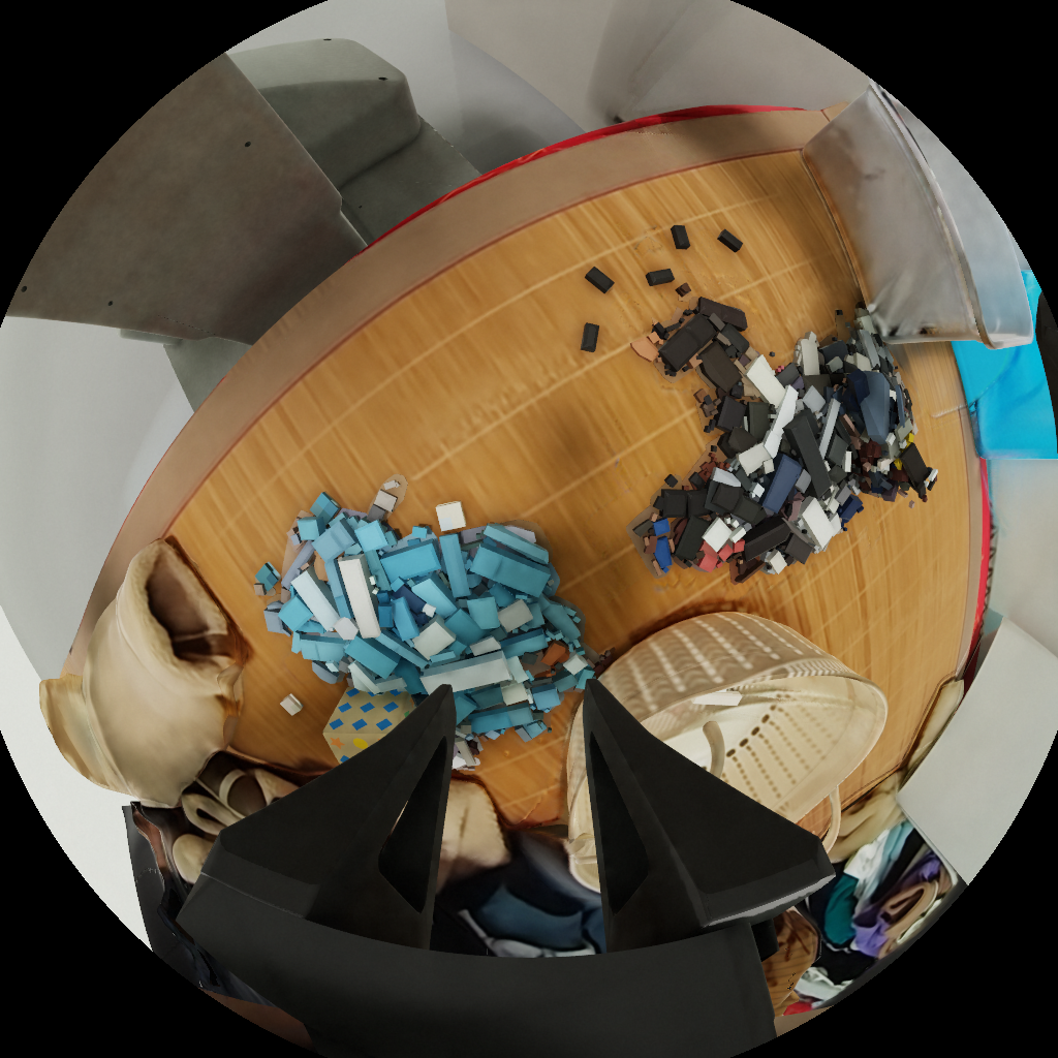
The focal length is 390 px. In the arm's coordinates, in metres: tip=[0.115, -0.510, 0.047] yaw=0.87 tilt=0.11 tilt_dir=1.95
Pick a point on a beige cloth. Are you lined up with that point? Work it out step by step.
Beige cloth: at (168, 631)
Where the gripper would land: (512, 546)
Gap right in the picture: about -0.253 m
Gap up in the picture: about -0.046 m
Picture right, in the arm's axes = (cos(yaw), sin(yaw)) = (cos(0.87), sin(0.87)) = (0.645, 0.764)
Picture up, in the arm's axes = (-sin(yaw), cos(yaw)) = (-0.764, 0.645)
Move = gap right * picture right + gap up * picture up = -0.253 * (0.645, 0.764) + (-0.046) * (-0.764, 0.645) = (-0.128, -0.223) m
Goal = tip + move = (0.115, -0.510) + (-0.128, -0.223) = (-0.013, -0.733) m
Distance to move = sqrt((-0.128)^2 + (-0.223)^2) = 0.257 m
Lined up (within 0.02 m)? 0.257 >= 0.02, so no
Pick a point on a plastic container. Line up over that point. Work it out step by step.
Plastic container: at (895, 293)
Where the gripper would land: (512, 546)
Gap right in the picture: about 0.290 m
Gap up in the picture: about 0.204 m
Picture right, in the arm's axes = (cos(yaw), sin(yaw)) = (cos(0.87), sin(0.87)) = (0.645, 0.764)
Picture up, in the arm's axes = (-sin(yaw), cos(yaw)) = (-0.764, 0.645)
Move = gap right * picture right + gap up * picture up = 0.290 * (0.645, 0.764) + 0.204 * (-0.764, 0.645) = (0.031, 0.353) m
Goal = tip + move = (0.115, -0.510) + (0.031, 0.353) = (0.146, -0.157) m
Distance to move = sqrt(0.031^2 + 0.353^2) = 0.354 m
Already lined up (within 0.02 m)? 0.354 >= 0.02, so no
